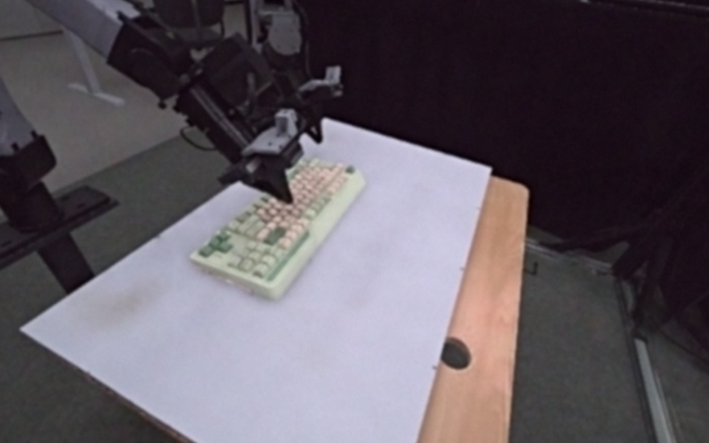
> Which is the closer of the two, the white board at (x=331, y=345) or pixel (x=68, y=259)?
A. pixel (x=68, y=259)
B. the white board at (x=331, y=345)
B
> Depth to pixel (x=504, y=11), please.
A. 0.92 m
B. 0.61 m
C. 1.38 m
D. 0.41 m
C
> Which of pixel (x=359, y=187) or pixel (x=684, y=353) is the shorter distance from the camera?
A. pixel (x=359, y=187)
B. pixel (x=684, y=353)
A
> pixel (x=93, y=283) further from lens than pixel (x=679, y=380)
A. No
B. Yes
A
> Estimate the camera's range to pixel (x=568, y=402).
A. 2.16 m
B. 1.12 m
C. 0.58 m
B
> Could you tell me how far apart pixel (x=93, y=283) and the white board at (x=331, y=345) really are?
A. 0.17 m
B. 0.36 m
B
